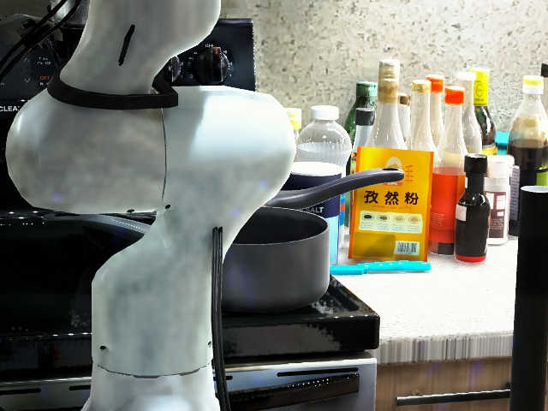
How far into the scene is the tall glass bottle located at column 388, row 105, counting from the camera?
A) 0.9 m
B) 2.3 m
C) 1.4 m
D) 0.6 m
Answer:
B) 2.3 m
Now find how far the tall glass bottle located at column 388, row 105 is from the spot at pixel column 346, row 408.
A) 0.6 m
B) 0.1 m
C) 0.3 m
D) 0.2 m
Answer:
A) 0.6 m
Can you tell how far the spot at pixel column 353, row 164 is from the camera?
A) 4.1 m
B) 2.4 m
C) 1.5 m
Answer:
B) 2.4 m
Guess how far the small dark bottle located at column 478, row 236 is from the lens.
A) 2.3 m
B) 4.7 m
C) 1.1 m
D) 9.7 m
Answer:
A) 2.3 m
